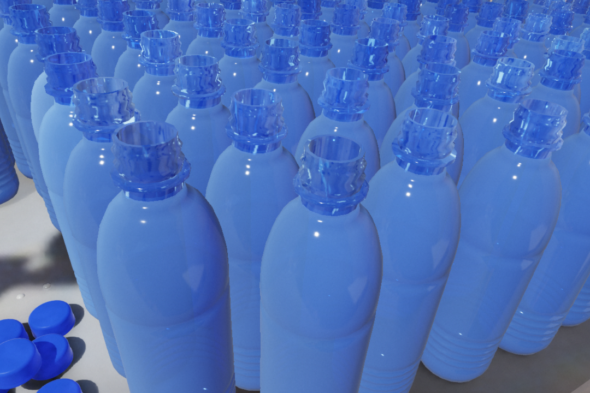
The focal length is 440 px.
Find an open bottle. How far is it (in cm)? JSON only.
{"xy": [333, 270], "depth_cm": 17.5}
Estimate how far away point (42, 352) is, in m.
0.30
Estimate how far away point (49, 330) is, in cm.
32.0
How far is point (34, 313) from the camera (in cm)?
32.7
